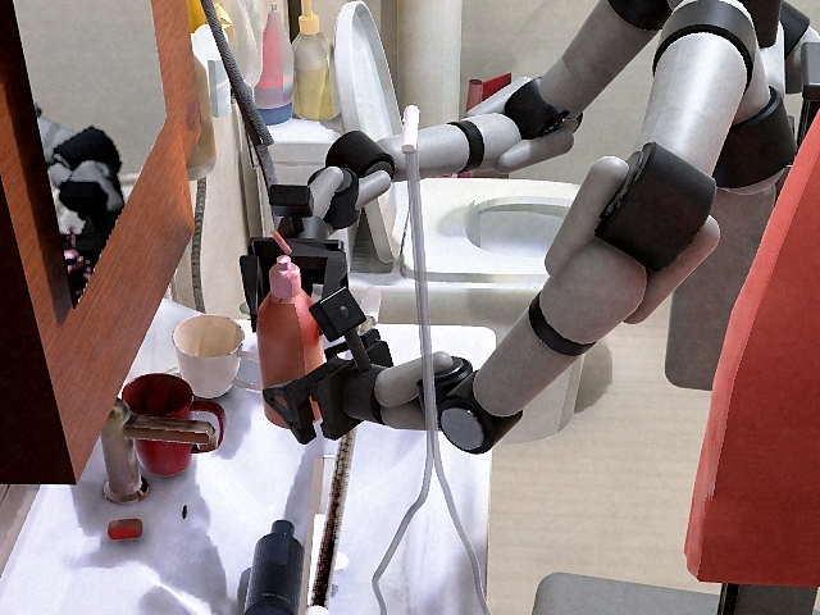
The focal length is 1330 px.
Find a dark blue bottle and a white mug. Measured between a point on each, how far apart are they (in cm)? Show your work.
Dark blue bottle: pixel (270, 552), depth: about 150.1 cm
White mug: pixel (194, 340), depth: about 164.0 cm
Offset across the image: about 26.0 cm
Depth offset = 164.0 - 150.1 = 13.9 cm
Total distance = sqrt(offset across the image^2 + depth offset^2) = sqrt(26.0^2 + 13.9^2) = 29.5 cm
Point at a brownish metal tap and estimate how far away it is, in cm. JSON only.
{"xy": [117, 427], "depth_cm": 141.9}
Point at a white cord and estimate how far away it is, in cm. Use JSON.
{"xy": [436, 452], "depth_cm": 106.1}
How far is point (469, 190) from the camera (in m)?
2.697
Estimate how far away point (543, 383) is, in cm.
115.8
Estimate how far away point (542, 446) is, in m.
2.736
